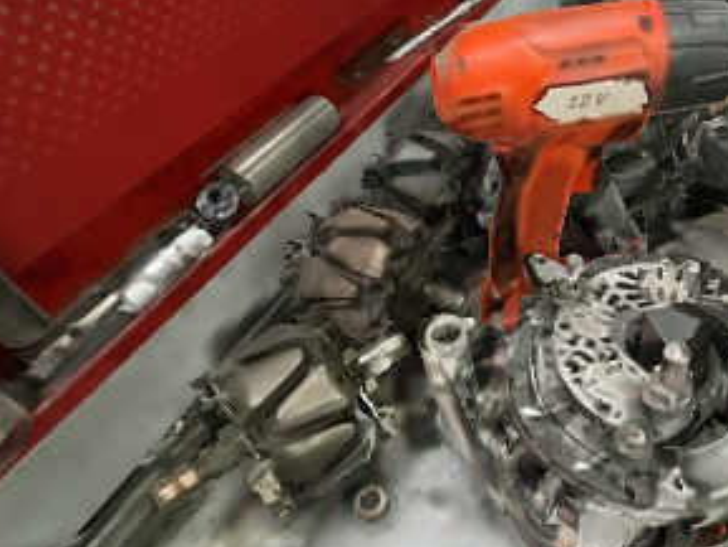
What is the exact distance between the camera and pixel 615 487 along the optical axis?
0.523 ft

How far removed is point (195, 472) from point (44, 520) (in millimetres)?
84

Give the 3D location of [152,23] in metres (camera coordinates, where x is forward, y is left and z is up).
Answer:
(0.289, 0.081, 0.109)

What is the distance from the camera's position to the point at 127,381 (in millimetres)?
361

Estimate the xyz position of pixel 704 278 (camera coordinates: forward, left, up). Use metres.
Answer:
(0.207, -0.142, -0.002)

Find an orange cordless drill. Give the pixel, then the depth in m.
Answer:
(580, 69), 0.206 m

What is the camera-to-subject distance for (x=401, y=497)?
0.321m

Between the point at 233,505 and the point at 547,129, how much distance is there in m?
0.265

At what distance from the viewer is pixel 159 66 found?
0.297 metres

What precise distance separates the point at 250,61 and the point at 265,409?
18.1 cm

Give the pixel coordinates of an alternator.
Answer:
[711, 465]

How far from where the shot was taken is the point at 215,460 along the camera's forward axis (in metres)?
0.312

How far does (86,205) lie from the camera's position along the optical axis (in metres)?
0.287

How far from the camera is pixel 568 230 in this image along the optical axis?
42.9 centimetres

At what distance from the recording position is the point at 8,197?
26.4 cm

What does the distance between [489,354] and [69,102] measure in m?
0.197
